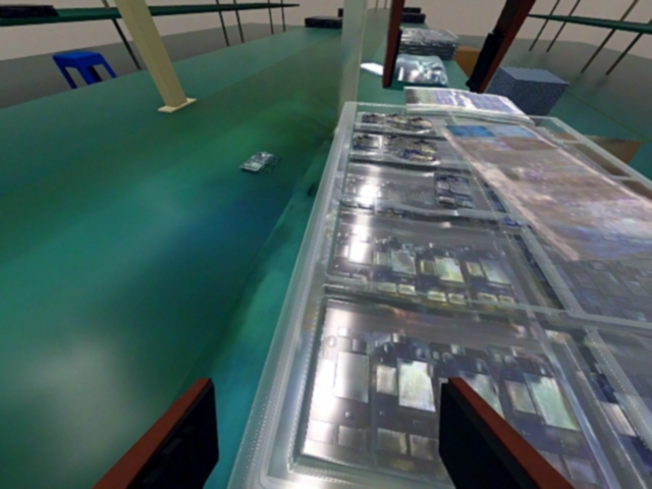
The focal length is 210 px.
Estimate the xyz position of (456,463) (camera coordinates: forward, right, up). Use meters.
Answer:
(0.059, 0.037, -0.062)

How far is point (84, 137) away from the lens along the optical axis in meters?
0.42

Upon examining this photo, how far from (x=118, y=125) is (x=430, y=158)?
2.112ft

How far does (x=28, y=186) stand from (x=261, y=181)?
0.35 meters

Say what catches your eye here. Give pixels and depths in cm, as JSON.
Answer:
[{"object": "circuit board", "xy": [456, 191], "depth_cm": 20.5}]

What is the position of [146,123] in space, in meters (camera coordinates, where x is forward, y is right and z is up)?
(0.468, -0.409, 0.275)

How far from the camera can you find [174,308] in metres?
0.20

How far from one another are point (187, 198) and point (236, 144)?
176 millimetres

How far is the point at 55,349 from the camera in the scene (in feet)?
0.57

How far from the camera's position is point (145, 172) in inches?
13.51

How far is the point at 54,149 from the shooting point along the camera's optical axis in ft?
1.26

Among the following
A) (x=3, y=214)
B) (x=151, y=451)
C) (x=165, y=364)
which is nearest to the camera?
(x=151, y=451)

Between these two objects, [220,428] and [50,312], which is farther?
[50,312]

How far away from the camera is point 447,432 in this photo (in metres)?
0.06

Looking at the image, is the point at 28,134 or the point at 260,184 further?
the point at 28,134

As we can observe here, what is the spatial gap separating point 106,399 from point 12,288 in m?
0.18

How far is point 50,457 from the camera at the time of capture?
133 mm

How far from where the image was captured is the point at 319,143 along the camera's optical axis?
42.7 cm
